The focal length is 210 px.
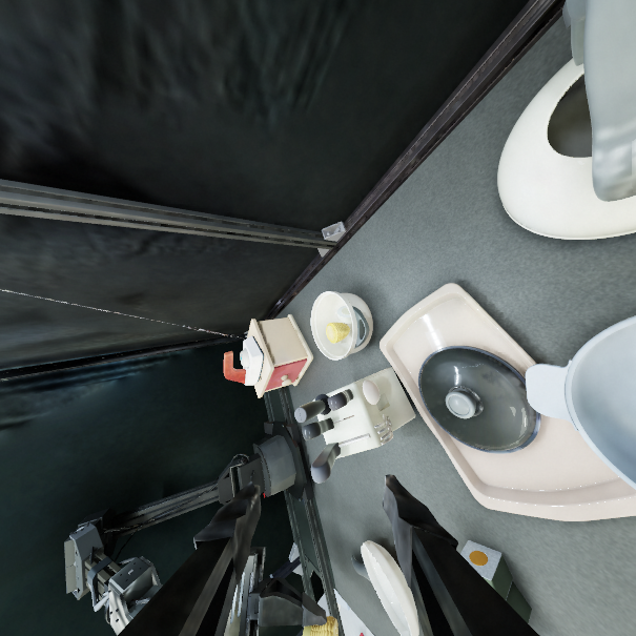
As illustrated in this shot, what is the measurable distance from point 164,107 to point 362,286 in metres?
0.299

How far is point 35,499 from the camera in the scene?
0.503 meters

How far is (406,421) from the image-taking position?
0.911ft

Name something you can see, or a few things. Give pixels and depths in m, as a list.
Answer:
- pale pink tray (536, 477): 0.194 m
- wooden box (284, 360): 0.484 m
- dark pot lid (479, 404): 0.210 m

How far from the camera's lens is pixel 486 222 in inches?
8.06

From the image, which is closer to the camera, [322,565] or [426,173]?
[426,173]

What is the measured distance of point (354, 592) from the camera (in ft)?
1.549

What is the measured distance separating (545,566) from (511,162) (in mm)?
367

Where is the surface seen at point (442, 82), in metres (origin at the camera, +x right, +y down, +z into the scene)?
(0.127, -0.237, 0.198)

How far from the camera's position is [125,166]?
19.9 centimetres

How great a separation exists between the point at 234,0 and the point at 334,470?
665 mm

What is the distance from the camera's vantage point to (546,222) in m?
0.145

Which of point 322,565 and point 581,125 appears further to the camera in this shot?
point 322,565

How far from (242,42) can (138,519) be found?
83.1 centimetres

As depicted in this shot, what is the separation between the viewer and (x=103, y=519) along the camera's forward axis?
474 mm

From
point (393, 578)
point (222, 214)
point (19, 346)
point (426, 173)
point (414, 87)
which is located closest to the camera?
point (414, 87)

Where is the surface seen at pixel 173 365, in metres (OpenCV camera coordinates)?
(-0.467, 0.154, 0.709)

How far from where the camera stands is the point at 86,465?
0.557 meters
